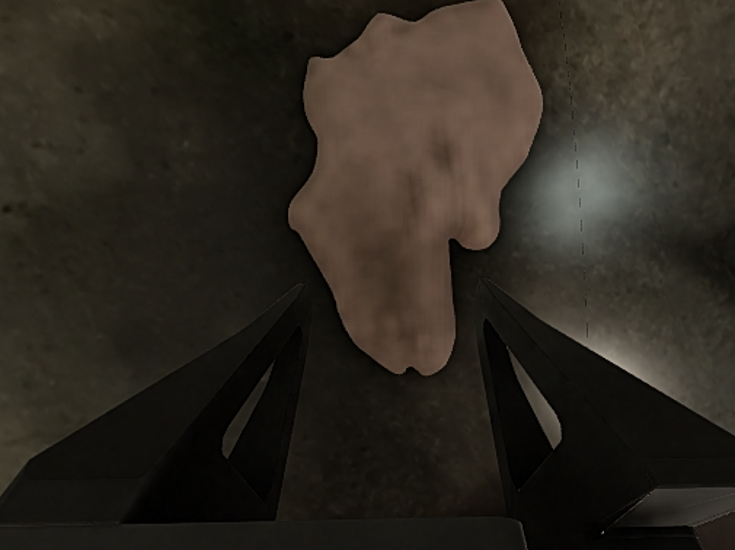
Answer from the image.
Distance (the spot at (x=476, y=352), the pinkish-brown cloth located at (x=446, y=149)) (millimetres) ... 123
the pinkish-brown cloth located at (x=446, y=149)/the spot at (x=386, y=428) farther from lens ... spot at (x=386, y=428)
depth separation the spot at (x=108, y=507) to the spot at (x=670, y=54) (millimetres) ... 126
